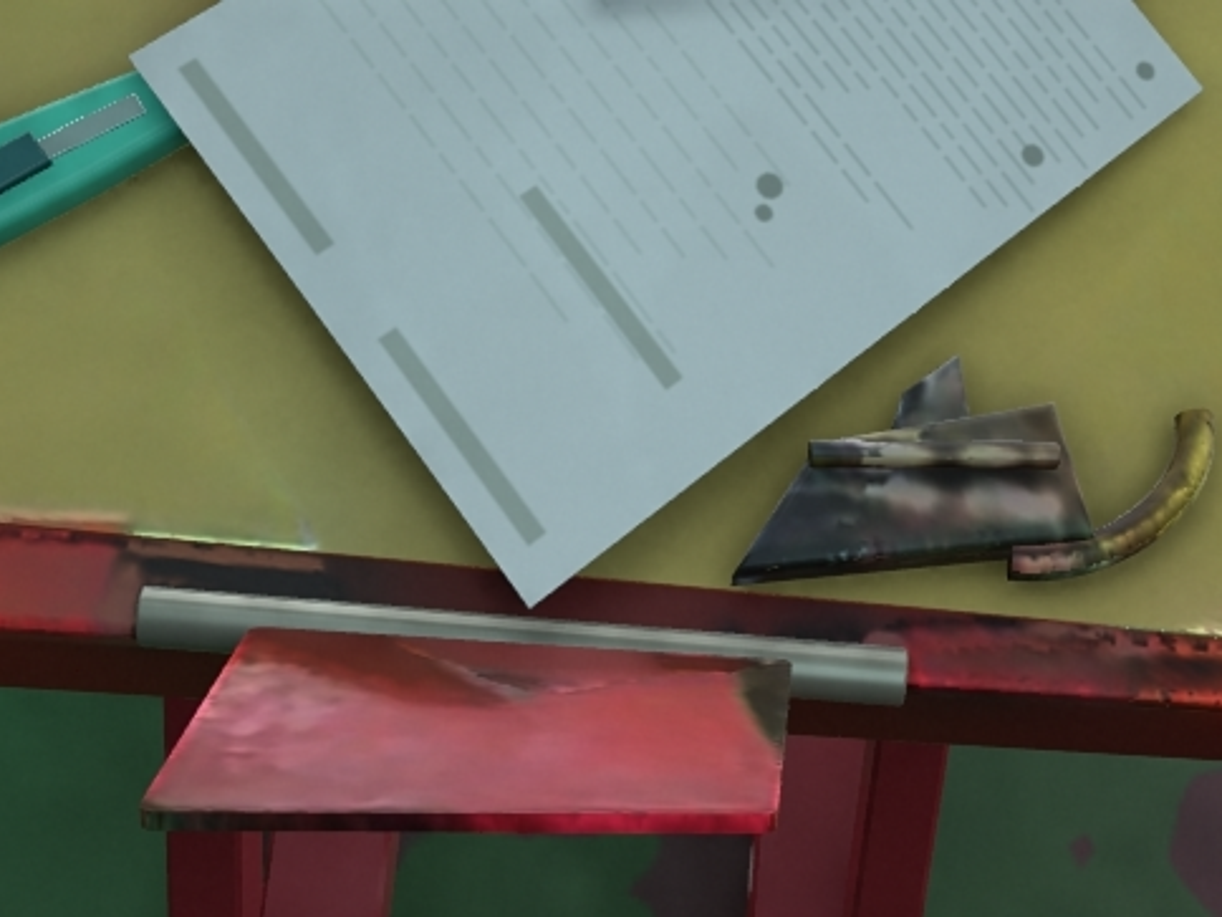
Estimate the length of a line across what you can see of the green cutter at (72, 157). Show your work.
True span ~ 2.9 cm
Edges: (45, 106), (93, 198)
Span in pixels = sqrt((93 - 45)**2 + (198 - 106)**2) = 104 px
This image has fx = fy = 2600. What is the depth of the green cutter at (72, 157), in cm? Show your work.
Distance = focal length * true span / span in pixels = 2600 * 2.9 / 104 = 72.5 cm
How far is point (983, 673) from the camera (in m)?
0.749
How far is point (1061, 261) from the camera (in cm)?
79.5
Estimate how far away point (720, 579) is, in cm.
74.5
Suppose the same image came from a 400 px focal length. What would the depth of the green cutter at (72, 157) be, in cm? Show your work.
Distance = focal length * true span / span in pixels = 400 * 2.9 / 104 = 11.2 cm
